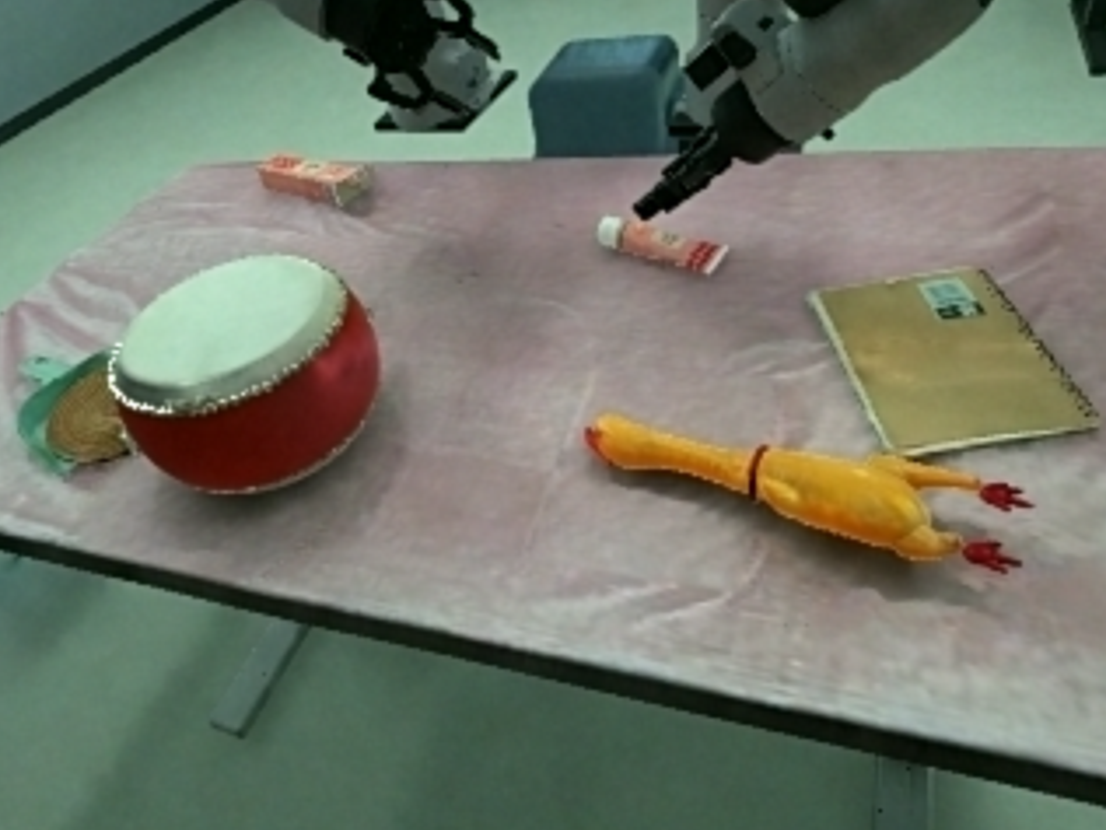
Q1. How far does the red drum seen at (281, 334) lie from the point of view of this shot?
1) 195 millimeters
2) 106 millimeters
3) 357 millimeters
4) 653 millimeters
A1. 4

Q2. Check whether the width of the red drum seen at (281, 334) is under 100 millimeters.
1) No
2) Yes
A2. 1

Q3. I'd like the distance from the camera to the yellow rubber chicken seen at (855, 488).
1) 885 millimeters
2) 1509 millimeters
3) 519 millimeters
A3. 3

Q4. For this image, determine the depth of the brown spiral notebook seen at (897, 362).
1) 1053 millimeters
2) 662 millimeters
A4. 2

